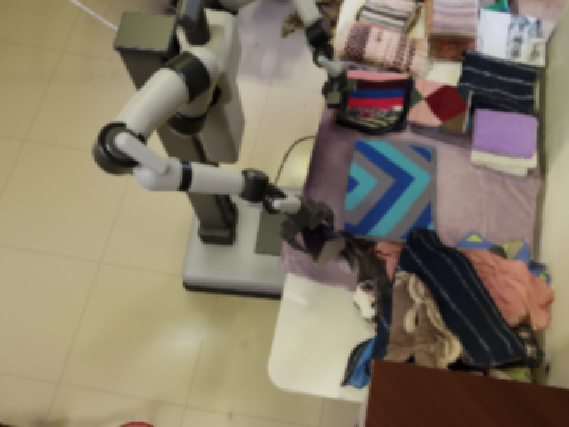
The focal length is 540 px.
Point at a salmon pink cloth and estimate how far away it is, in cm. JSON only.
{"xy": [516, 299], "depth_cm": 148.3}
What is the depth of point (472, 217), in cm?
169.9
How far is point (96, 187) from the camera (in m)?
2.490
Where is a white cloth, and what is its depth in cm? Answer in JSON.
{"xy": [503, 28], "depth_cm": 194.2}
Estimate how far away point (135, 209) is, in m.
2.461
